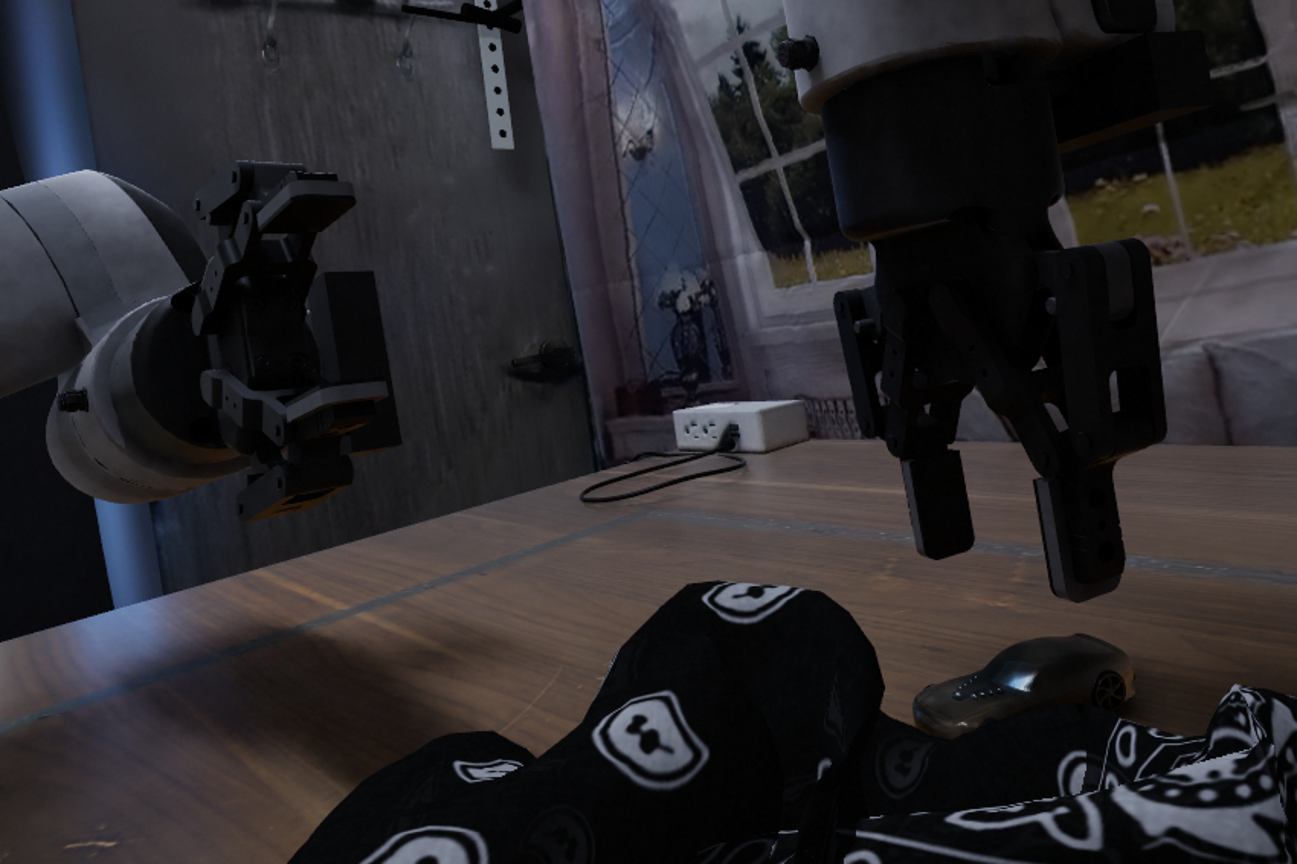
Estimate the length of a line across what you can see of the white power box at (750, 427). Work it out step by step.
Physical size: about 15.5 cm
Endpoints: (674, 430), (808, 426)
Apparent size = sqrt((808 - 674)^2 + (430 - 426)^2) = 134 px
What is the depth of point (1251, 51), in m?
0.619
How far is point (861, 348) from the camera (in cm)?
35.8
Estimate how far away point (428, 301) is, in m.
2.141
